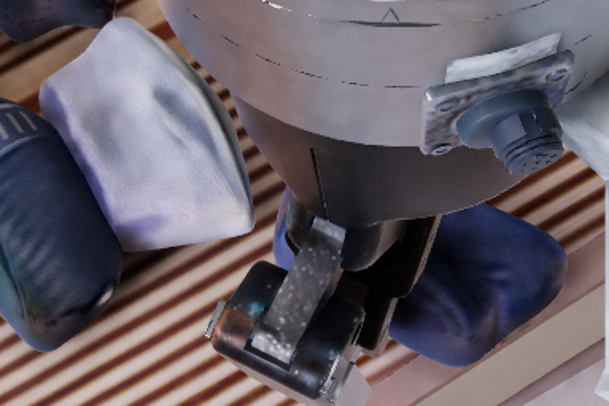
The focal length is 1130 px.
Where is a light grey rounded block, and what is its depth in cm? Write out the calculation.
Position in the image: (123, 139)
Endpoints: (92, 41), (210, 240)
Apparent span = sqrt((210 - 92)^2 + (240 - 41)^2) = 231 px
Physical span: about 8.1 cm
Distance = focal length * physical span / apparent span = 1130 * 8.1 / 231 = 39.6 cm
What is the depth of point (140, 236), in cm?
37.1
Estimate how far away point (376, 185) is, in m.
0.21
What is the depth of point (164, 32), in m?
0.42
